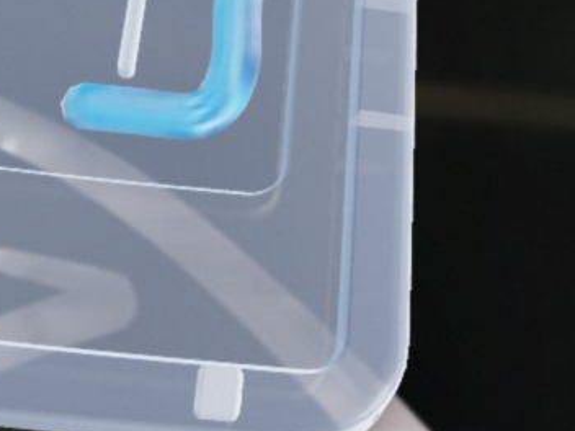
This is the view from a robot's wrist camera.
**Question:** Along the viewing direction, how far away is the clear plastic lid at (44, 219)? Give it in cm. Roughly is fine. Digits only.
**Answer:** 30

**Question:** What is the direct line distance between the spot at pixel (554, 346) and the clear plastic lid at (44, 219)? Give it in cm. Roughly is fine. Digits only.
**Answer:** 16

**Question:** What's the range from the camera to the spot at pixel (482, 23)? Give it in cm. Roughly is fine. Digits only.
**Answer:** 35

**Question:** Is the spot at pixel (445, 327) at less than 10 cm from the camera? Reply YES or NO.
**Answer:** NO

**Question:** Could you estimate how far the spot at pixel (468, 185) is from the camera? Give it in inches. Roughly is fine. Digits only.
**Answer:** 13

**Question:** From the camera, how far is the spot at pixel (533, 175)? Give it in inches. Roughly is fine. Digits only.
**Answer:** 13

